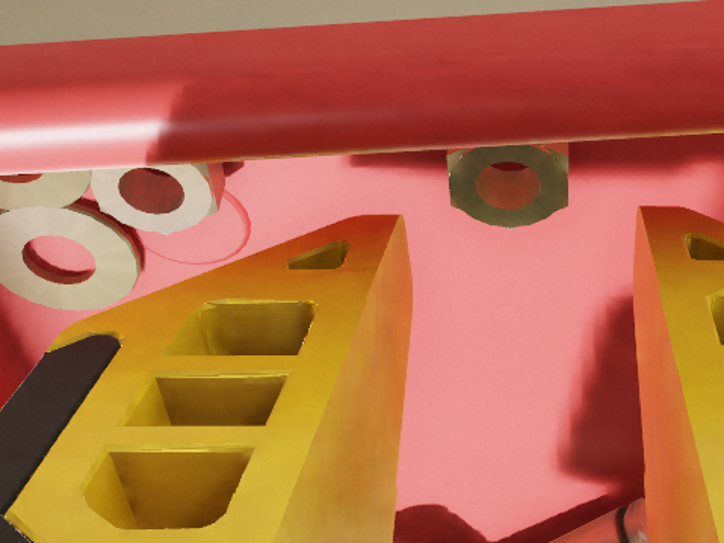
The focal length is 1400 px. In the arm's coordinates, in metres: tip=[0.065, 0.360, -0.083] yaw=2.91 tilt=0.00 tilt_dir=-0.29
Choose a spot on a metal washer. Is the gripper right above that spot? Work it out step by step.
Metal washer: at (86, 226)
Spot straight below the gripper: (528, 154)
Offset right in the image ≈ -0.052 m
Offset up in the image ≈ -0.010 m
Image right, in the arm's axes = (cos(yaw), sin(yaw)) = (cos(2.91), sin(2.91)) = (-0.973, 0.230)
Image up, in the arm's axes = (-sin(yaw), cos(yaw)) = (-0.230, -0.973)
Move = offset right × image right + offset up × image up = -0.052 × (-0.973, 0.230) + (-0.010) × (-0.230, -0.973) = (0.053, -0.002) m
New position = tip + move = (0.065, 0.360) + (0.053, -0.002) = (0.118, 0.358) m
Length of the move = √(0.053² + (-0.002)²) = 0.053 m
Lined up (within 0.02 m)? 0.053 ≥ 0.02, so no
